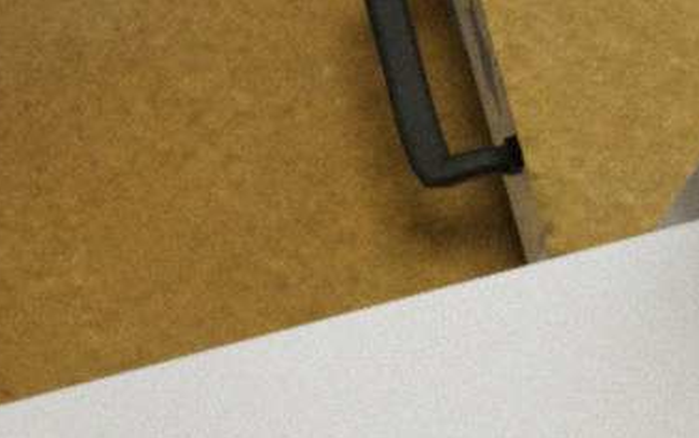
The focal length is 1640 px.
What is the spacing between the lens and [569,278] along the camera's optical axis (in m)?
0.760

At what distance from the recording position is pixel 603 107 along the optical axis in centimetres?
119.9

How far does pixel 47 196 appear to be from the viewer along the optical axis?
1.436 metres

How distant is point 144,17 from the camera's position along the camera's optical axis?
4.827 feet

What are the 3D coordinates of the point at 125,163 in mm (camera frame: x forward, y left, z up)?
(1441, 197, 49)

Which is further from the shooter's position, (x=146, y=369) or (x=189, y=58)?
(x=189, y=58)

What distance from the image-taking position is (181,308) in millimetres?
1409

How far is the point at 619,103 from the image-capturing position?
47.22 inches

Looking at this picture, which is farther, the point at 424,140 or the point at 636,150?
the point at 424,140

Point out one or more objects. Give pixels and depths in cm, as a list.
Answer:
- drawer [418, 136]: 127.2 cm

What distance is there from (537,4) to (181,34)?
381 millimetres

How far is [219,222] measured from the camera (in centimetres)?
142.5

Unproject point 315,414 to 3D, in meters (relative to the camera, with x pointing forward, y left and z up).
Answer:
(0.753, 0.015, -0.090)

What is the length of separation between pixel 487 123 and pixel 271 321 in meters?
0.257

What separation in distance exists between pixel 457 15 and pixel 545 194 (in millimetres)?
306

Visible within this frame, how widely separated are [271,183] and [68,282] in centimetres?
19.6

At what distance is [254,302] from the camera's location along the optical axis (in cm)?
140.8

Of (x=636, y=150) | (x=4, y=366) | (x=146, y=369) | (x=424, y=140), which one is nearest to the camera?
(x=146, y=369)
